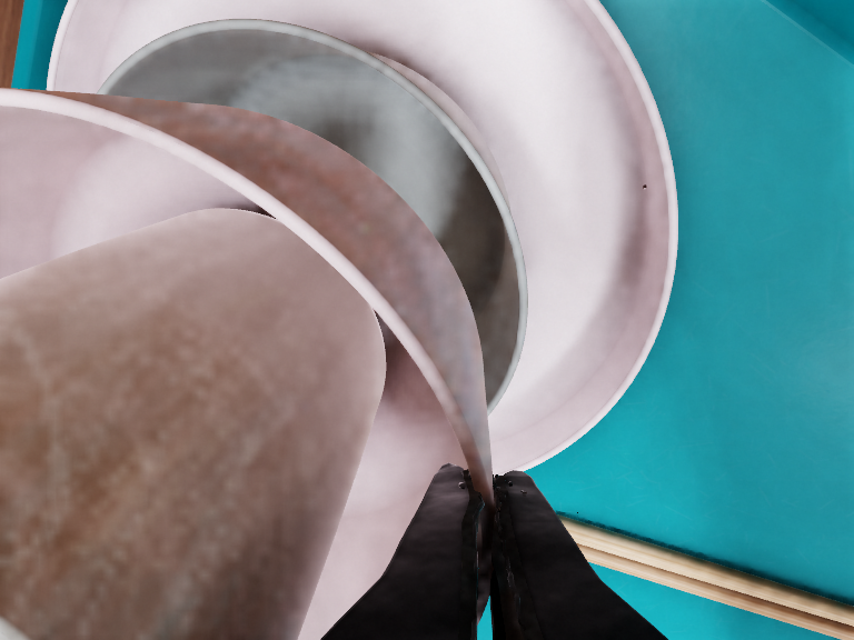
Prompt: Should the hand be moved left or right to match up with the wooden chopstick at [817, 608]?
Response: right

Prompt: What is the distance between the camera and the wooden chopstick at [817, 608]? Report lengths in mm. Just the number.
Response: 220

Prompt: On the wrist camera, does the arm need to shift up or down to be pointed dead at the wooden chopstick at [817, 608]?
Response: down

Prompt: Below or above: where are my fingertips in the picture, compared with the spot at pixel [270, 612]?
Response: above

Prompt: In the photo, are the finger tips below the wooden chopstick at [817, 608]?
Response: no

